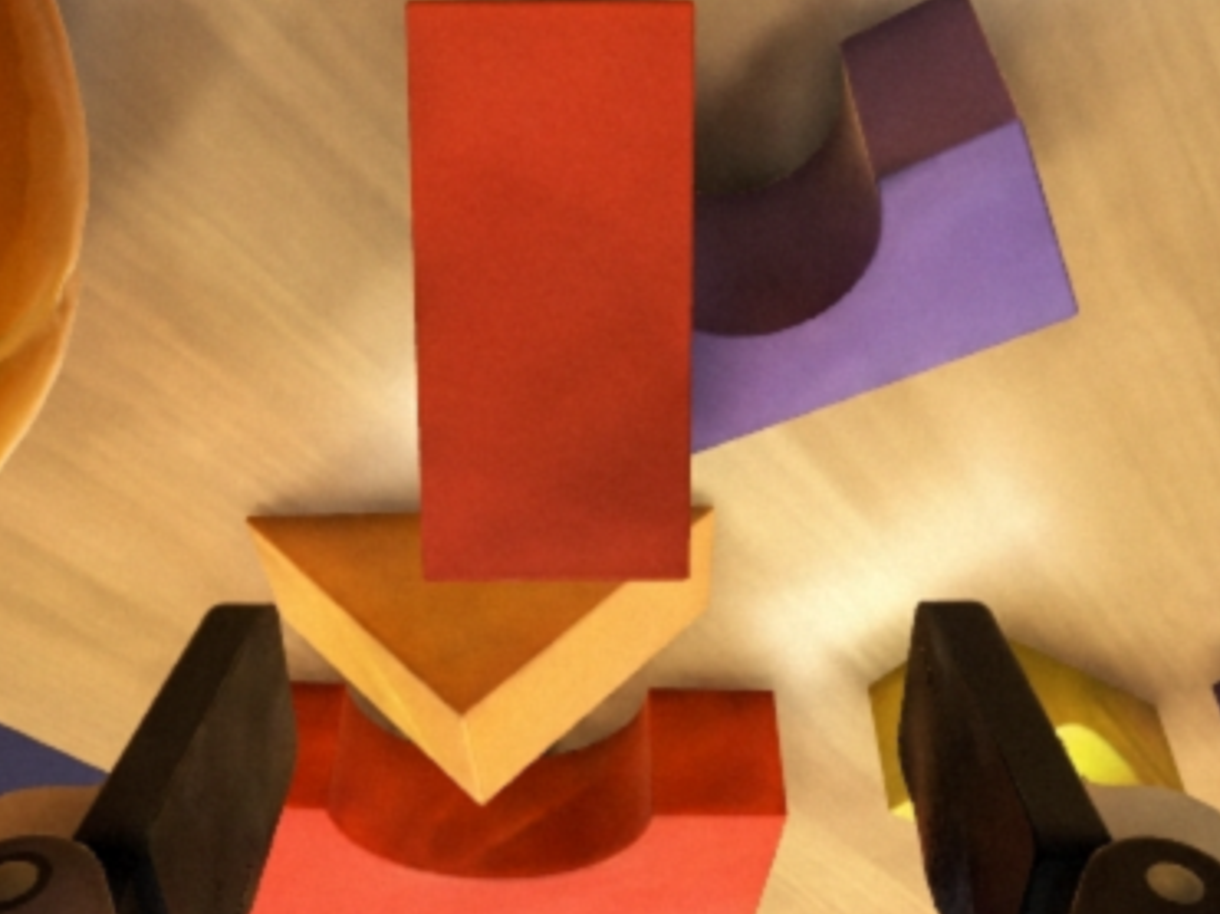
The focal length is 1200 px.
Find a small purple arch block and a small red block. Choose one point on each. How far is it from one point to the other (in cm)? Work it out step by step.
Small purple arch block: pixel (863, 271), depth ≈ 17.3 cm
Small red block: pixel (580, 294), depth ≈ 15.6 cm
Difference in the image plane ≈ 4.1 cm
Depth difference = 17.3 - 15.6 = 1.7 cm
Straight-line distance = sqrt(difference in the image plane^2 + depth difference^2) = sqrt(4.1^2 + 1.7^2) = 4.4 cm
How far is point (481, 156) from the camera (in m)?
0.153
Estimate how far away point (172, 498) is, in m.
0.264
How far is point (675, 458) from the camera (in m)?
0.160
